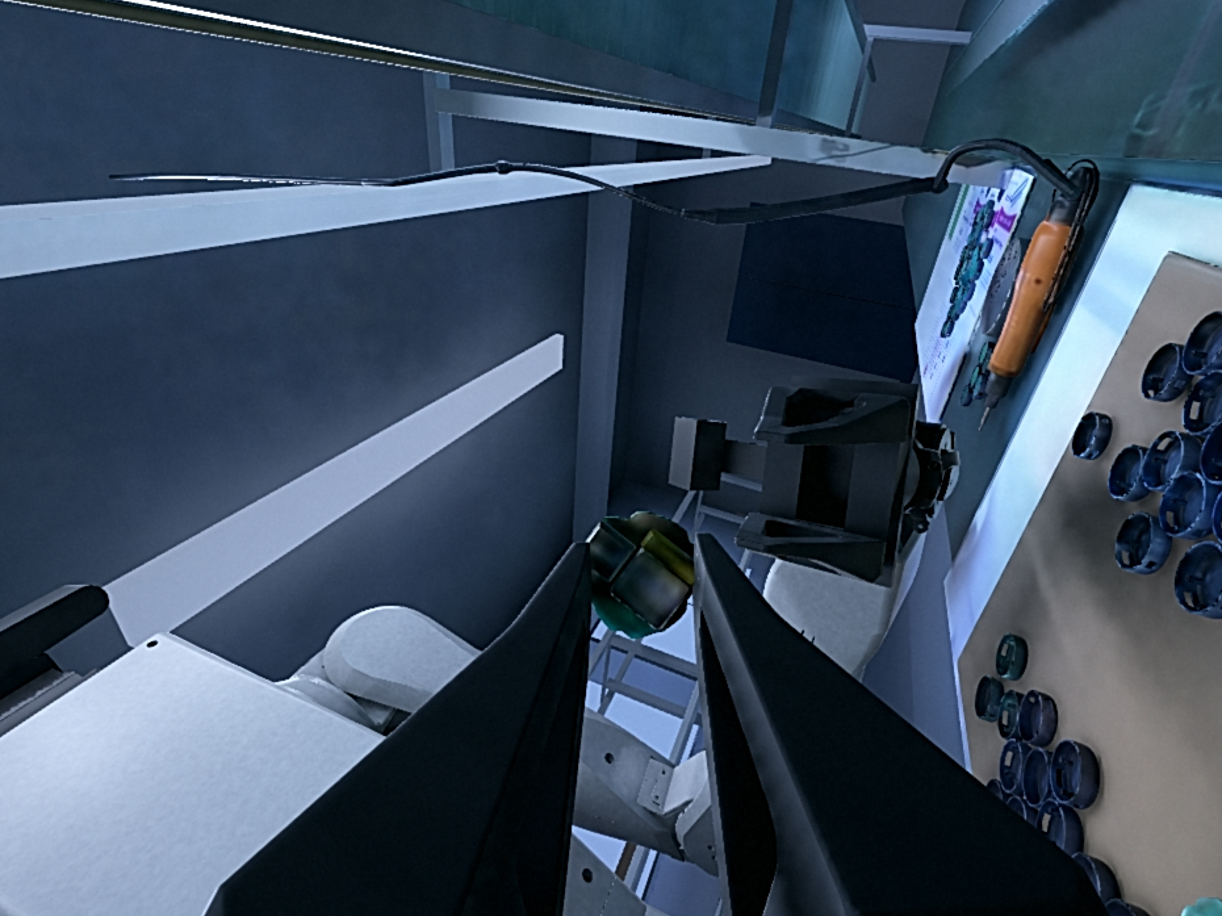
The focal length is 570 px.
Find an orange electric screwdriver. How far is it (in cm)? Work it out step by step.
Location: (1013, 348)
Edge pixels: (981, 430), (1089, 160)
Apparent size = √((1089 - 981)² + (430 - 160)²) = 291 px
Actual size ≈ 26.3 cm
Distance = focal length · actual size / apparent size = 570 · 26.3 / 291 = 51.5 cm
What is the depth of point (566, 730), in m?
0.096
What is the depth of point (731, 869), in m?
0.083
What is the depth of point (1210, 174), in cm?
34.0
